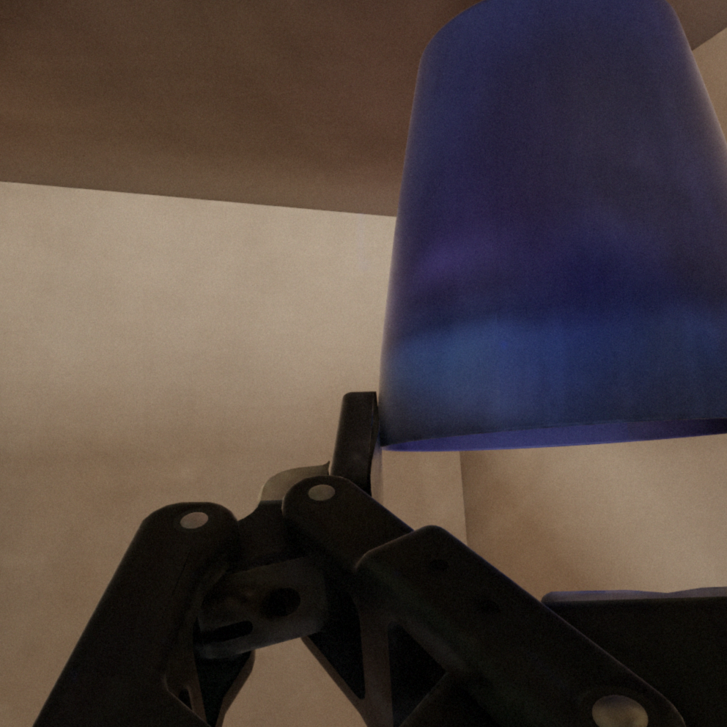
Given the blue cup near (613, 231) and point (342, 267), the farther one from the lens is point (342, 267).
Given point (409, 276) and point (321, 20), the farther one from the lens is point (321, 20).
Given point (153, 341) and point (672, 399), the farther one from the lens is point (153, 341).
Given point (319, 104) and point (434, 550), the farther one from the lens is point (319, 104).
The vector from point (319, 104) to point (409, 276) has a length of 0.12 m.
